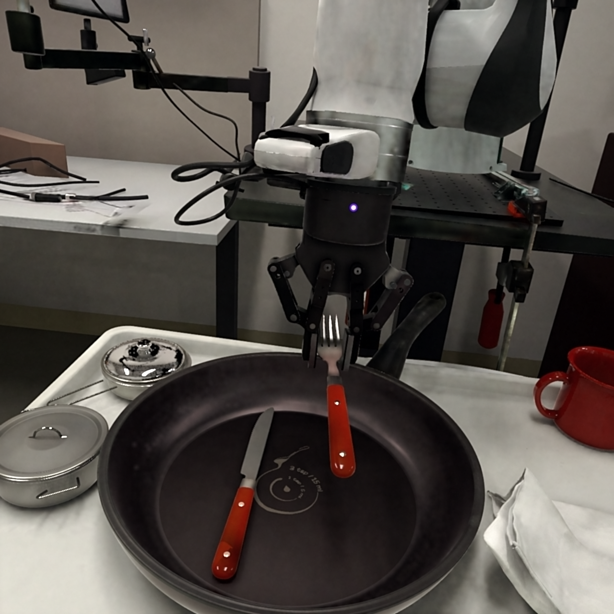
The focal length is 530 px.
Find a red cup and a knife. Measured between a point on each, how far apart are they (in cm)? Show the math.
Red cup: at (594, 405), depth ≈ 54.2 cm
Knife: at (232, 541), depth ≈ 39.9 cm
Offset in the image plane ≈ 36.1 cm
Depth offset = 54.2 - 39.9 = 14.3 cm
Straight-line distance = sqrt(offset in the image plane^2 + depth offset^2) = sqrt(36.1^2 + 14.3^2) = 38.8 cm
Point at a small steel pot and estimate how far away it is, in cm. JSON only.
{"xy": [47, 494], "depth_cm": 40.6}
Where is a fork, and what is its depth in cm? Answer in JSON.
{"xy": [341, 461], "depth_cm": 38.1}
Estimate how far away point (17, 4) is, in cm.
51.8
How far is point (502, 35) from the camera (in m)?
0.406
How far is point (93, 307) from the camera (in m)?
2.162
